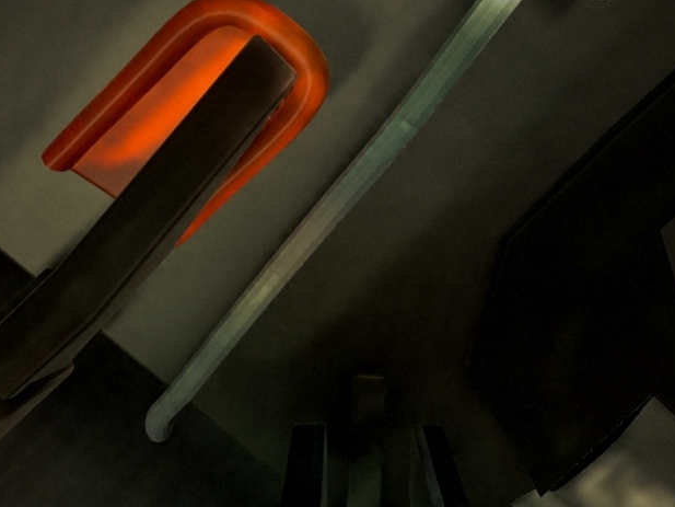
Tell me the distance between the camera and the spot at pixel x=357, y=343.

7 inches

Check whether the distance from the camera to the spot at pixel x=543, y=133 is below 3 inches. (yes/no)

no

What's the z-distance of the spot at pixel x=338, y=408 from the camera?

7 inches

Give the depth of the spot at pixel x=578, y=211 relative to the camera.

6 inches

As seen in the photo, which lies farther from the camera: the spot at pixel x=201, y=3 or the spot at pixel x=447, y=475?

the spot at pixel x=447, y=475

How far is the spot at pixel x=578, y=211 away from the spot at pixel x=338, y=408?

3 inches

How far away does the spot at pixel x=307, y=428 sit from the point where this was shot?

6 inches

